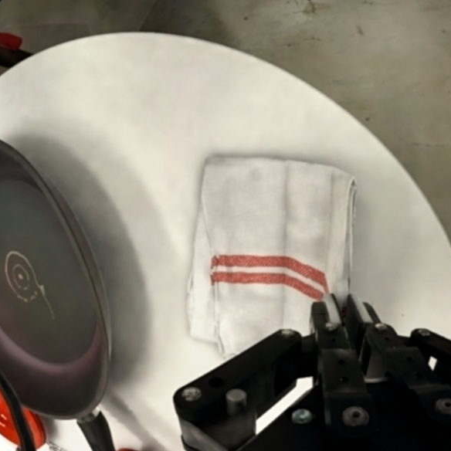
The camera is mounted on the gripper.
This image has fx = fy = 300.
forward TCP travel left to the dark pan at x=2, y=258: 0.07 m
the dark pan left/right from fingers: 0.35 m to the left
